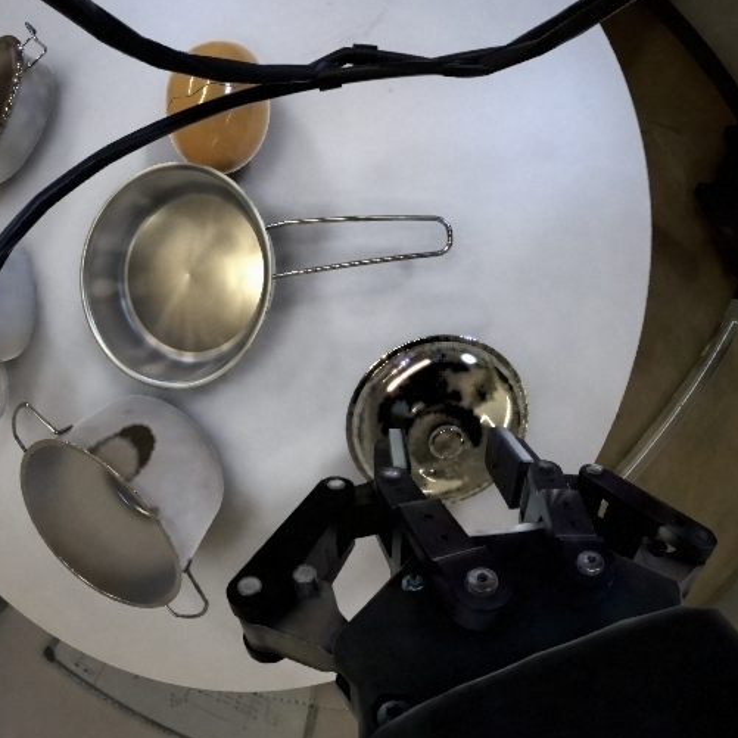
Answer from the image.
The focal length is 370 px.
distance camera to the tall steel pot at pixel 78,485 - 0.161 m.
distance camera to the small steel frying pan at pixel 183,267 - 0.158 m.
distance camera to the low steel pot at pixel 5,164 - 0.120 m.
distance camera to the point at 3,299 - 0.133 m.
